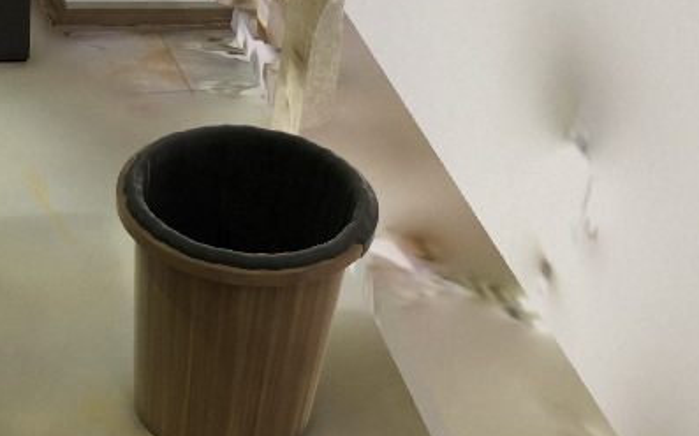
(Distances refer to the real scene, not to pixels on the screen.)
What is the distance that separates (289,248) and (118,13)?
77.2 centimetres

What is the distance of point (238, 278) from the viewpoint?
1.18 meters

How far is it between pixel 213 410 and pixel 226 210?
0.713 feet

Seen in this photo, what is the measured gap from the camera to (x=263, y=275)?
1180 millimetres

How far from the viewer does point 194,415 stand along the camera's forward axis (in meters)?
1.31

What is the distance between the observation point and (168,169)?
1332mm

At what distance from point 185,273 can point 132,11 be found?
0.93 meters

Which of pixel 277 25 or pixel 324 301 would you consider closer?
pixel 324 301

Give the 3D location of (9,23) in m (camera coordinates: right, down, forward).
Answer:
(-0.480, -0.275, 1.895)

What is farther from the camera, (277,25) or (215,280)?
(277,25)

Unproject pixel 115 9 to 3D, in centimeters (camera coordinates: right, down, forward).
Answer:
(-35.5, -31.6, 203.6)

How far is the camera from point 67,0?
6.576 ft

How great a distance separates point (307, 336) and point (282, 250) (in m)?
0.16

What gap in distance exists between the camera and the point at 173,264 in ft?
3.90

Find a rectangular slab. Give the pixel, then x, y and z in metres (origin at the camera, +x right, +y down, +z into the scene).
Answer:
(55, 13), at (-0.443, -0.309, 2.023)

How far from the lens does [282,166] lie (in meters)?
1.37

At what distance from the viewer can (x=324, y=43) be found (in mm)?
1659

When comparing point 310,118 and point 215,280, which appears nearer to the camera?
point 215,280

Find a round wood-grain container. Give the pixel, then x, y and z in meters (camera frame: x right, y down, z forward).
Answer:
(205, 352), at (-0.134, 0.125, 1.260)
